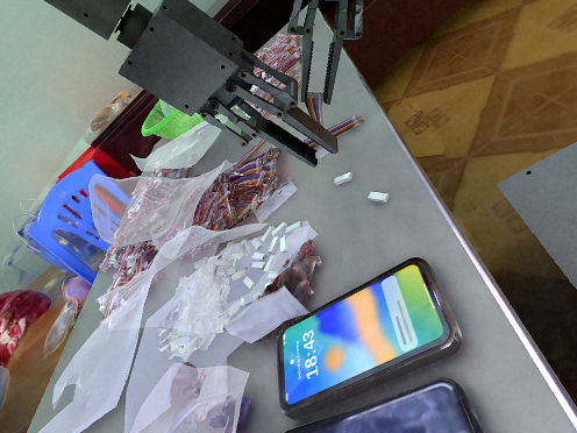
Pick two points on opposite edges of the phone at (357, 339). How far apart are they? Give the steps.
Physical span ≈ 7.6 cm
Edges: (339, 296), (377, 387)
Span in pixels = √((377 - 339)² + (387 - 296)²) = 99 px
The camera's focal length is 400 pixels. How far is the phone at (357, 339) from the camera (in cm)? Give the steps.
Distance = focal length × physical span / span in pixels = 400 × 7.6 / 99 = 30.7 cm
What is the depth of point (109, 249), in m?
0.87
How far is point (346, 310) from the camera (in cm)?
32.5
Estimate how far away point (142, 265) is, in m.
0.70
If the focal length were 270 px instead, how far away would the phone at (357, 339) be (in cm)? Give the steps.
Distance = focal length × physical span / span in pixels = 270 × 7.6 / 99 = 20.7 cm
